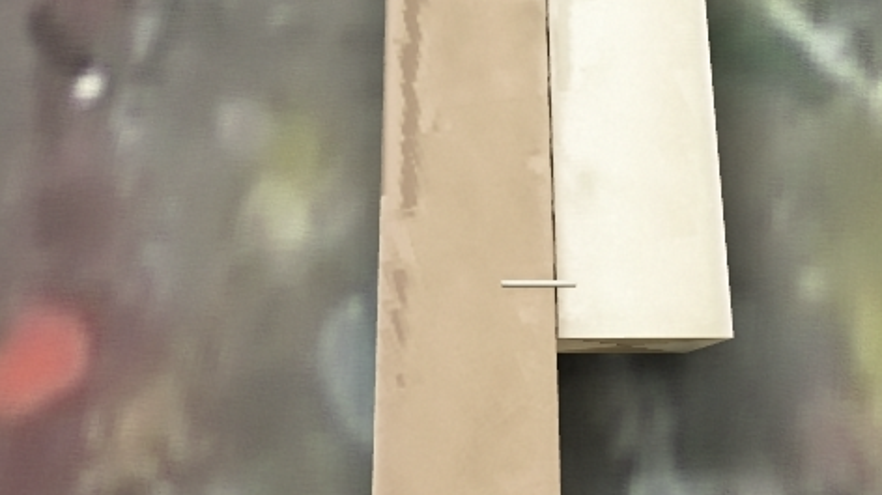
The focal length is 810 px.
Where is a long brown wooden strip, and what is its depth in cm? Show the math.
Location: (505, 161)
Edges: (379, 216), (723, 226)
Size in the image = √((723 - 379)² + (226 - 216)²) = 344 px
Physical size ≈ 4.9 cm
Depth = focal length × physical size / size in the image = 810 × 4.9 / 344 = 11.5 cm
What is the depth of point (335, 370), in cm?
13.4
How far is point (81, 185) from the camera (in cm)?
14.2
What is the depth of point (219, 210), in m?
0.14
